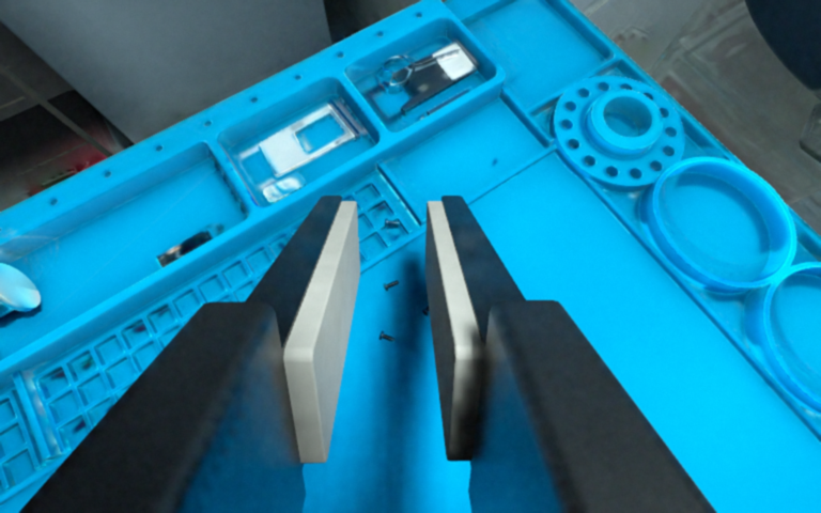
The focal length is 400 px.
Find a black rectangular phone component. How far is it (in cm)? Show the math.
Position in the image: (429, 74)
Edge pixels: (405, 93), (467, 56)
Apparent size = √((467 − 405)² + (93 − 56)²) = 72 px
True size ≈ 2.5 cm
Depth = focal length × true size ÷ apparent size = 400 × 2.5 ÷ 72 = 13.9 cm
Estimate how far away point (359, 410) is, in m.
0.10
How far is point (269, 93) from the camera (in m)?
0.12
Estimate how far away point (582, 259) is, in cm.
11.4
